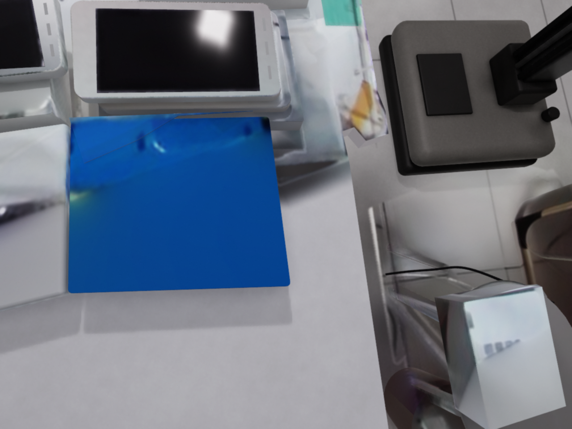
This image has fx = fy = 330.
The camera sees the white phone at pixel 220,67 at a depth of 10.2in.
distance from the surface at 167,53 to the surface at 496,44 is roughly 46.3in
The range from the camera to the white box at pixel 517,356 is 23.9in.
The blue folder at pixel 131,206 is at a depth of 9.4in.
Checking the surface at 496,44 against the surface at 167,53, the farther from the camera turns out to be the surface at 496,44.
